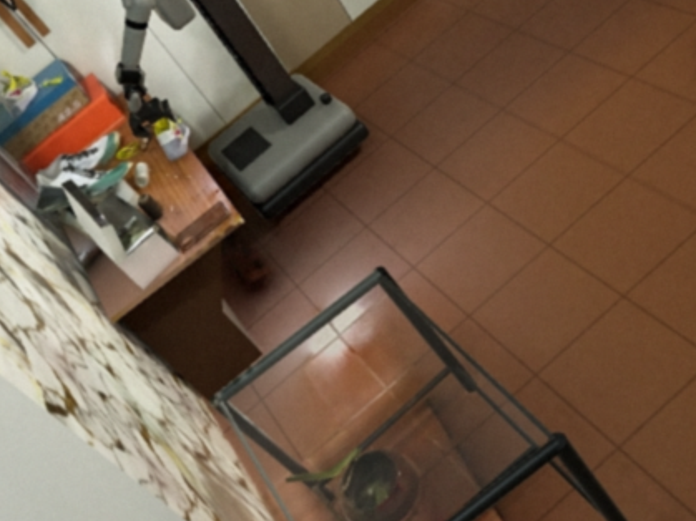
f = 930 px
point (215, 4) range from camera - 3.02 metres.
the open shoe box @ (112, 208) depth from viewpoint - 2.72 metres.
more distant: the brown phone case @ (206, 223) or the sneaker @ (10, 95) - The sneaker.
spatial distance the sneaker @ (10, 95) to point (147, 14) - 0.79 metres.
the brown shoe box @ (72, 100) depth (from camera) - 3.12 metres.
